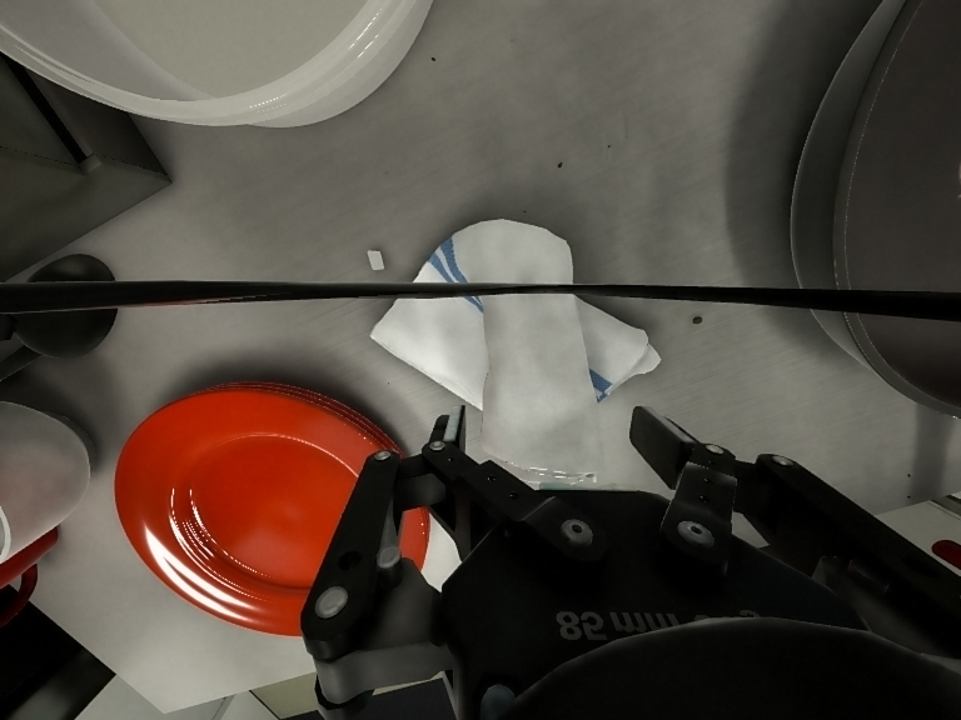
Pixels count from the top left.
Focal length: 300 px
how far left right up down to get on the point at [262, 605]
Use metres. 0.24 m to the left, 0.23 m down
From where this photo was taken, how far away is the point at [56, 395] in metres? around 0.25 m
What's the fingertip-to-target distance if the target is the point at [959, 401] in metres? around 0.27 m
How far forward along the gripper's axis does the point at [262, 605] sit relative to the gripper's fingertips in metres? around 0.05 m
Which side of the fingers is the point at [56, 395] on, and how far over in metres? 0.40 m to the left
